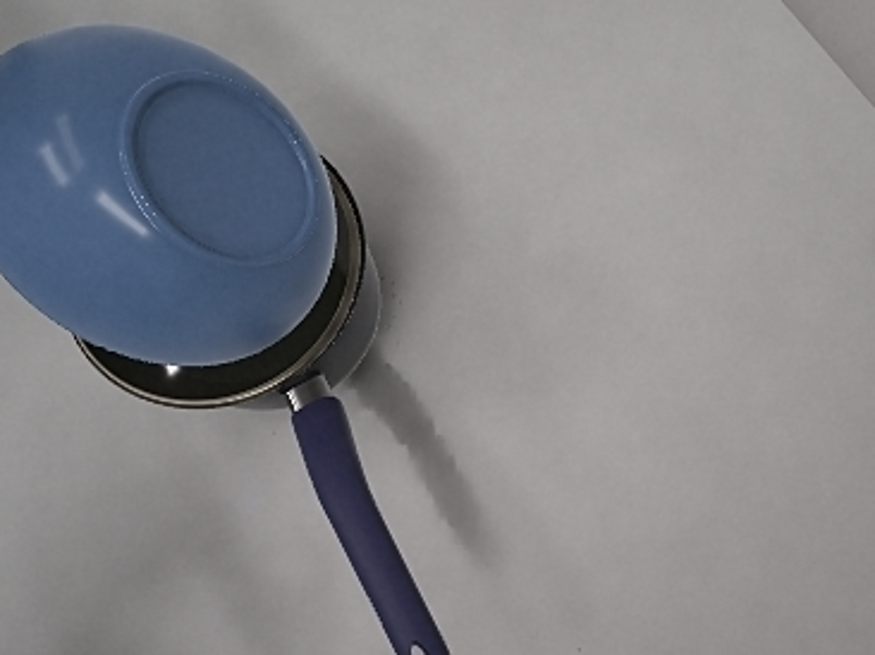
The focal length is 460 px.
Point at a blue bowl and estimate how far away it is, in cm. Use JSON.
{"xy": [137, 247], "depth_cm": 14.1}
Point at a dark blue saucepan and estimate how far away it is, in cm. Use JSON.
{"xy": [338, 488], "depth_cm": 22.2}
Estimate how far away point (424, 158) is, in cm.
35.1
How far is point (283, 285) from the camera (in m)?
0.175
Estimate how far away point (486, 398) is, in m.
0.322
